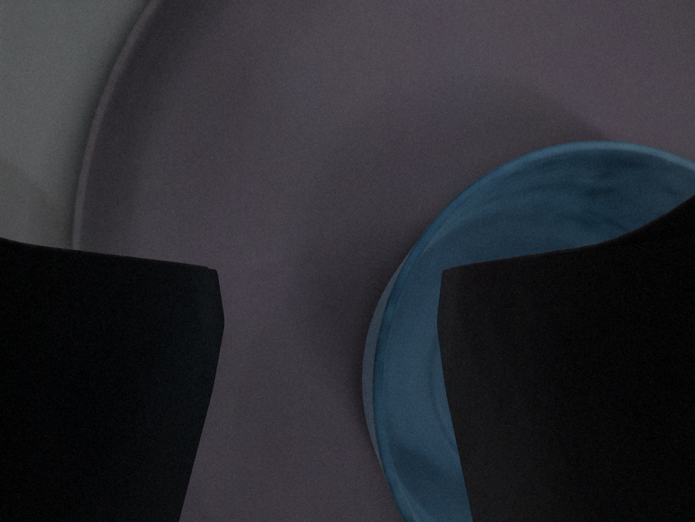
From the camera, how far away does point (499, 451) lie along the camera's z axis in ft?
0.251

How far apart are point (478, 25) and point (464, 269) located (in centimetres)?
15.6

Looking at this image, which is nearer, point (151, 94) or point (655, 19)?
point (151, 94)

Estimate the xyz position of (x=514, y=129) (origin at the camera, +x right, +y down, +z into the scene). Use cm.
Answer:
(5.1, -4.1, 22.5)

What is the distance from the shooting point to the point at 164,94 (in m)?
0.206

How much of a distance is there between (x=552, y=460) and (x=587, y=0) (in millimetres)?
210

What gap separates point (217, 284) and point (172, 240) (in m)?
0.097

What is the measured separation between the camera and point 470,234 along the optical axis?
21.5 cm

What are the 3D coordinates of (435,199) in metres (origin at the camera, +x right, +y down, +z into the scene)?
(0.026, -0.018, 0.219)

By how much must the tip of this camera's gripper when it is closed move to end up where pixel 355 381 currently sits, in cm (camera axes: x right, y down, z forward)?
(0.5, 2.9, 9.5)

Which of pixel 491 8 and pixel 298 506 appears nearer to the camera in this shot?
pixel 298 506

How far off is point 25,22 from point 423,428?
16.1cm

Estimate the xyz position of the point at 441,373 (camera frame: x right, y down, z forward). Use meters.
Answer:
(0.027, 0.032, 0.210)

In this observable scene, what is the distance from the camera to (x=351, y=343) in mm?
210

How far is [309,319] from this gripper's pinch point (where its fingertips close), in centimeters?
9.5

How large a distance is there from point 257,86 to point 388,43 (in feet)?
0.137

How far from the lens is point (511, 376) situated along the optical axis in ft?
0.232

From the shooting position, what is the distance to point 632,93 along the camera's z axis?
0.770 feet

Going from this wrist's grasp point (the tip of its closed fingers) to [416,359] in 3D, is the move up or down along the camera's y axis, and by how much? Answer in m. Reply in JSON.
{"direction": "down", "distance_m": 0.023}

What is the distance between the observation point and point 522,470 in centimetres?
6.8

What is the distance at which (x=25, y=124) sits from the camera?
0.204 m

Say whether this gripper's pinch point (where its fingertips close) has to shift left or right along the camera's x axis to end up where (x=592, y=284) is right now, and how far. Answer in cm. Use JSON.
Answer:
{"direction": "right", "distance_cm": 1.9}

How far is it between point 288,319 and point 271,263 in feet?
0.054

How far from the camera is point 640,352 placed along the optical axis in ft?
0.139

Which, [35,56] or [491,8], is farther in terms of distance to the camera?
[491,8]
